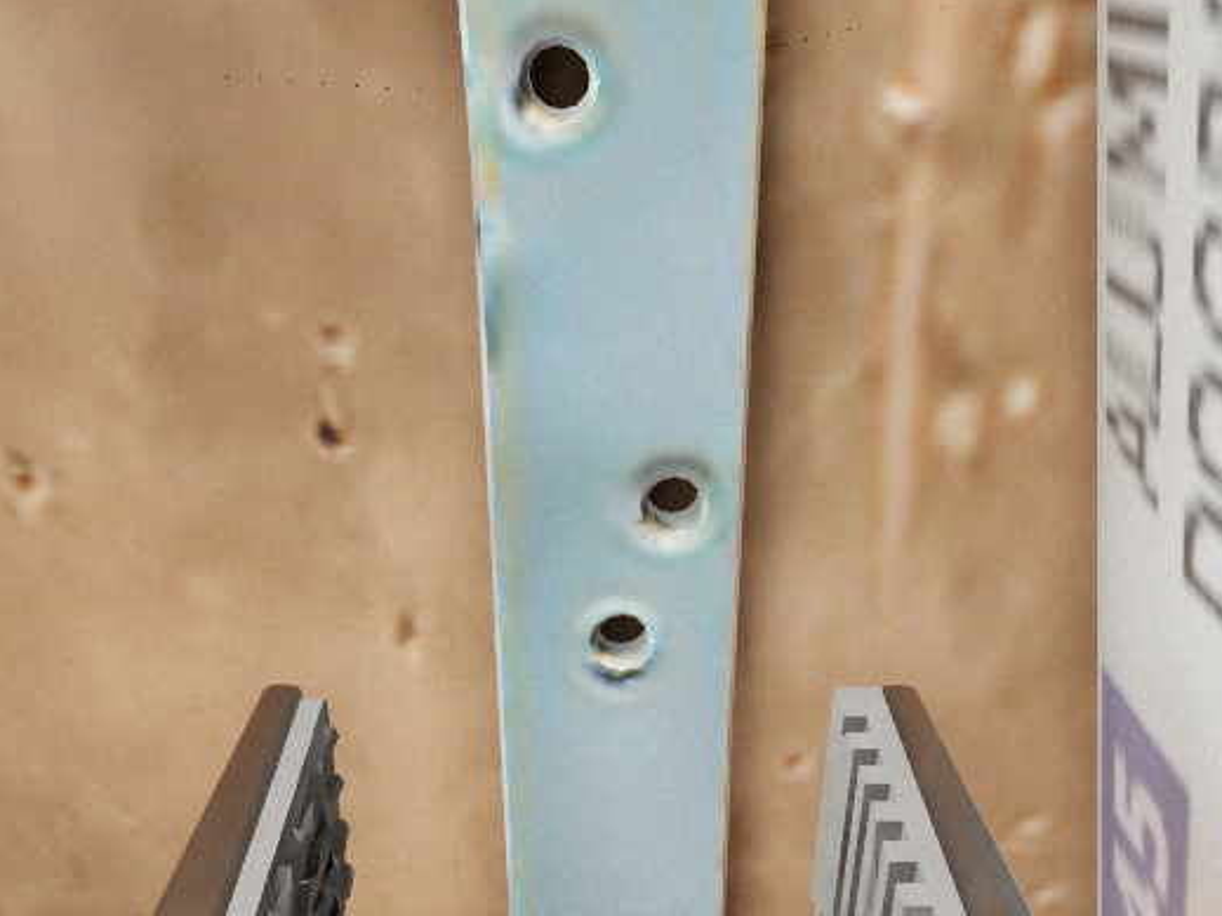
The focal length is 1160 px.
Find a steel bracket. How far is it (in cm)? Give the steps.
Pixel: (658, 309)
Edge pixels: (485, 445), (745, 445)
Size in pixels = 745 - 485 = 260 px
Physical size ≈ 2.6 cm
Depth = focal length × physical size / size in pixels = 1160 × 2.6 / 260 = 11.6 cm
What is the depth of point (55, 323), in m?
0.116
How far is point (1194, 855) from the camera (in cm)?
11.0
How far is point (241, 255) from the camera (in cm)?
11.3
